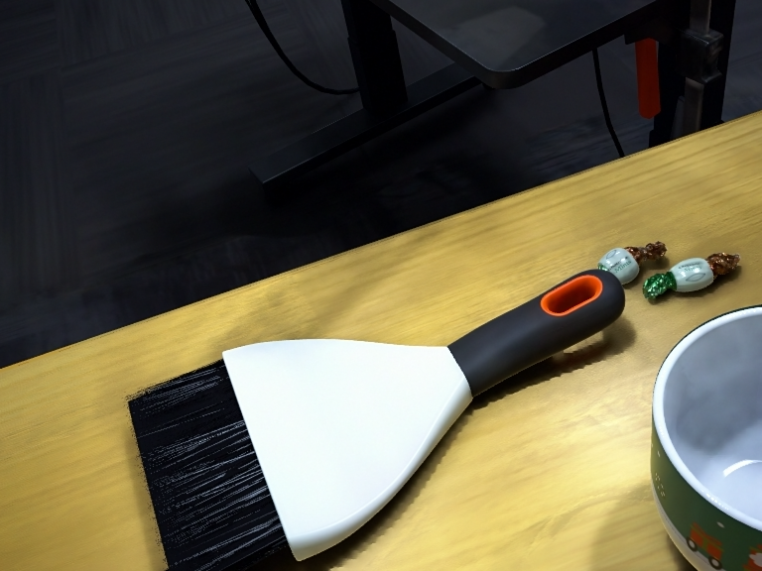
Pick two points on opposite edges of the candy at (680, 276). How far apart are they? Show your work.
Real size ≈ 5.6 cm
Opposite edges: (643, 286), (736, 263)
Size in the image = √((736 - 643)² + (286 - 263)²) = 96 px
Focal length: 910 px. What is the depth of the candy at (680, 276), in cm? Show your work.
Distance = focal length × real size / size in the image = 910 × 5.6 / 96 = 53.1 cm
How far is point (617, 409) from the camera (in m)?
0.49
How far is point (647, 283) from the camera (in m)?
0.55
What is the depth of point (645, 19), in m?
0.76
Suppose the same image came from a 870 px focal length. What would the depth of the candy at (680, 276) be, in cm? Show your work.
Distance = focal length × real size / size in the image = 870 × 5.6 / 96 = 50.8 cm
